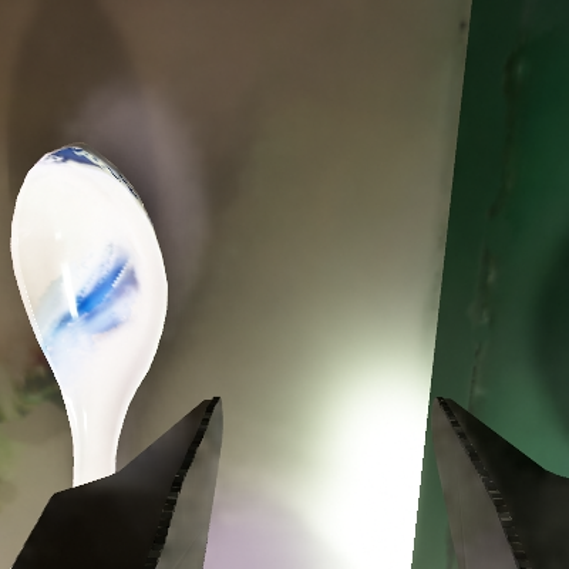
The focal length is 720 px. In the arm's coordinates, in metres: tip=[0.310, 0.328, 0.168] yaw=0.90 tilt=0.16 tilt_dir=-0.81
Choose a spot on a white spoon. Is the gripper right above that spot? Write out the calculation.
White spoon: at (111, 275)
Going straight down, the gripper lands at: (328, 224)
Error right in the image ≈ -0.052 m
Error up in the image ≈ -0.010 m
Image right, in the arm's axes = (cos(yaw), sin(yaw)) = (cos(0.90), sin(0.90)) = (0.622, 0.783)
Image up, in the arm's axes = (-sin(yaw), cos(yaw)) = (-0.783, 0.622)
Move = error right × image right + error up × image up = -0.052 × (0.622, 0.783) + (-0.010) × (-0.783, 0.622) = (-0.025, -0.047) m
Goal = tip + move = (0.310, 0.328) + (-0.025, -0.047) = (0.285, 0.281) m
Distance to move = √((-0.025)² + (-0.047)²) = 0.053 m
Lined up (within 0.02 m)? 0.053 ≥ 0.02, so no
